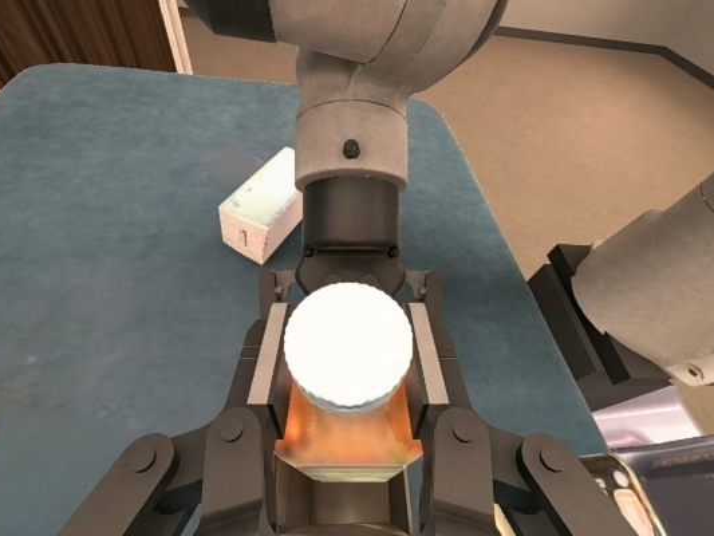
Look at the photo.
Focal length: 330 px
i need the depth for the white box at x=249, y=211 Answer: 33.7 centimeters
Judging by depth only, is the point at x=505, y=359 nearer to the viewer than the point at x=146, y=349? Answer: no
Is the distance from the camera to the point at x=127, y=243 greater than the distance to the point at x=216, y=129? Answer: no
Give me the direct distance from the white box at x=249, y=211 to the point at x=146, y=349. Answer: 15.9 centimeters
